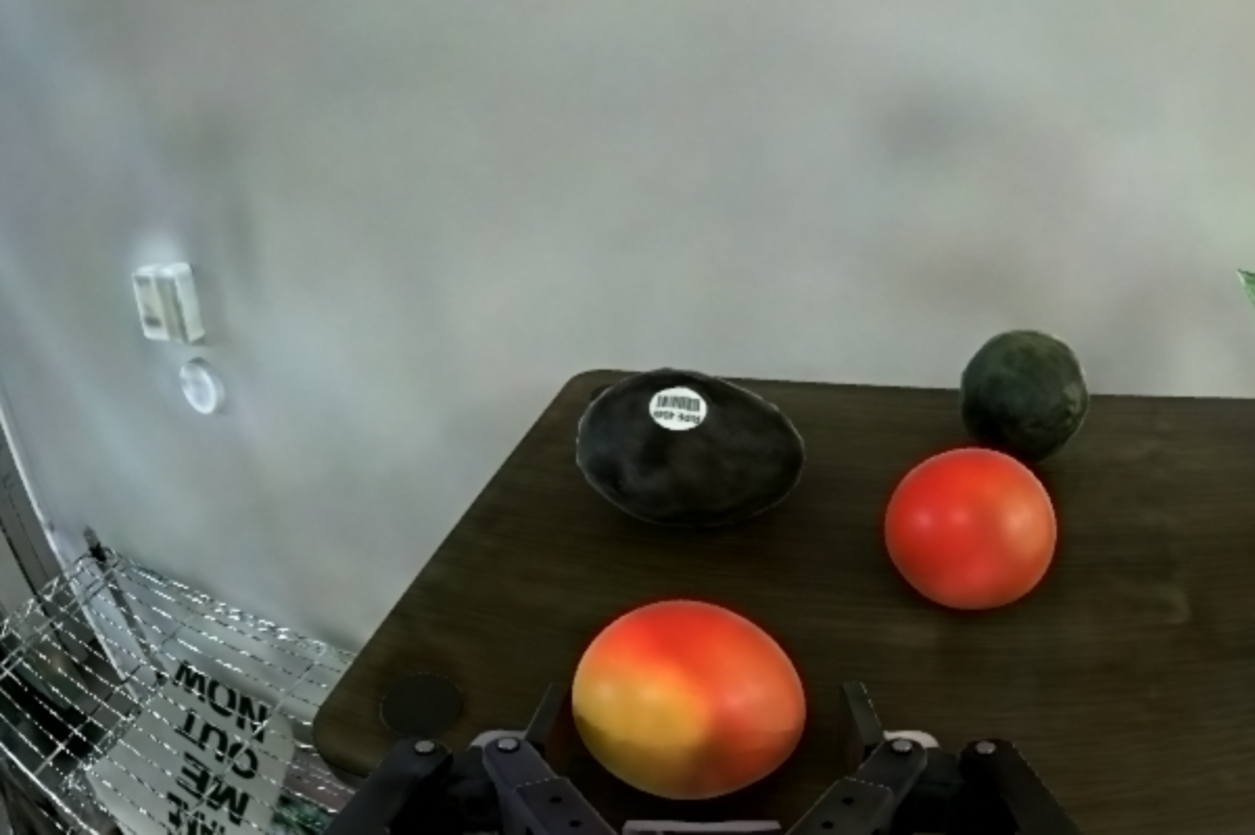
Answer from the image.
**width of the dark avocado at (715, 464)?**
0.063 metres or so.

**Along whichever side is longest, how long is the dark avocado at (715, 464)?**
I'd guess 0.089 metres.

